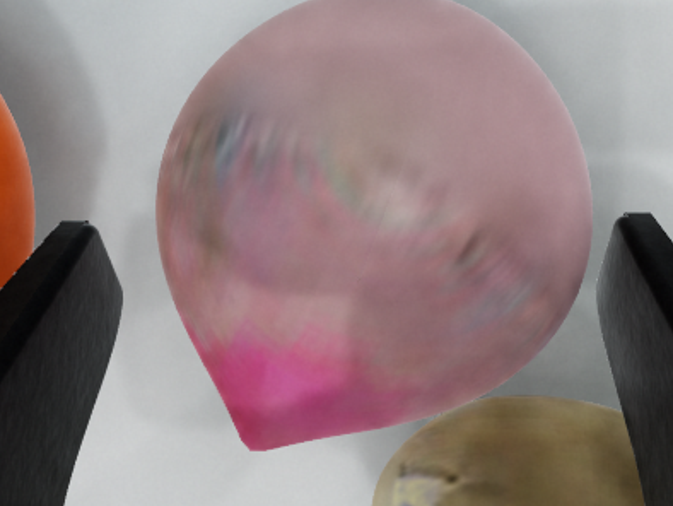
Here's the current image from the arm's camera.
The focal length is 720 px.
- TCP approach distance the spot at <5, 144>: 1 cm
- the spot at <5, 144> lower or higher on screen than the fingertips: higher
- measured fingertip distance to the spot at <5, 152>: 6 cm
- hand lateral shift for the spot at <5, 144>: 6 cm left
